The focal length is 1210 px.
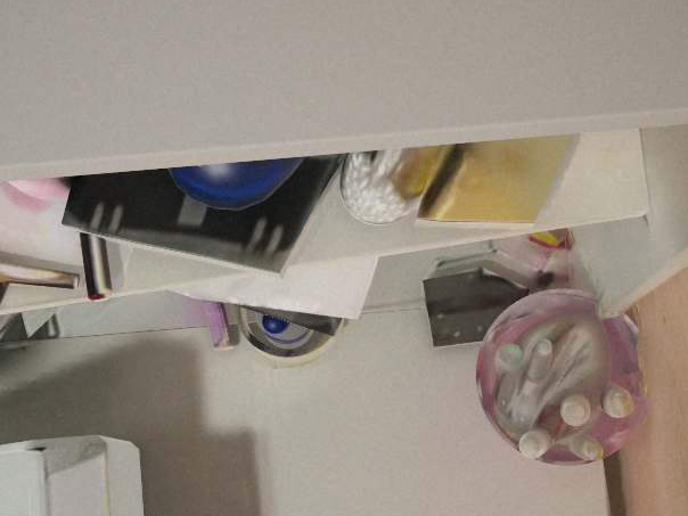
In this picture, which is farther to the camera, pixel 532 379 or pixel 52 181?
pixel 532 379

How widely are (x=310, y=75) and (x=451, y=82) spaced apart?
43 mm

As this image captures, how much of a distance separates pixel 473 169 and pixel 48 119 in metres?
0.42

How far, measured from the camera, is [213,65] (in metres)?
0.37

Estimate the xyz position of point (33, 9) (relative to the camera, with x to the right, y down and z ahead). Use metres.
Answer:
(-0.095, -0.076, 0.373)

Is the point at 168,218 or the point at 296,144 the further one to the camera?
the point at 168,218

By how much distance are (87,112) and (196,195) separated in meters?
0.35

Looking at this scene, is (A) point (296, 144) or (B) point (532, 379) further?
(B) point (532, 379)

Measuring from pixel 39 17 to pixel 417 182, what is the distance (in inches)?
15.80

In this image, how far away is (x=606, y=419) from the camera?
1011 millimetres

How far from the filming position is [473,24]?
36.9 centimetres

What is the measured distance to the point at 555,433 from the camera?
93.7 cm

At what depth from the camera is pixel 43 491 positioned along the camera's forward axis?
0.89 m

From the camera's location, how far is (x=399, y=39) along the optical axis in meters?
0.37

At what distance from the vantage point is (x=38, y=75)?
369 mm

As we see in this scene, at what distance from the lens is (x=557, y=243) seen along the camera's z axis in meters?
1.06

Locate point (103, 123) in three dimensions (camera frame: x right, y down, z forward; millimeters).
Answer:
(-73, -40, 366)
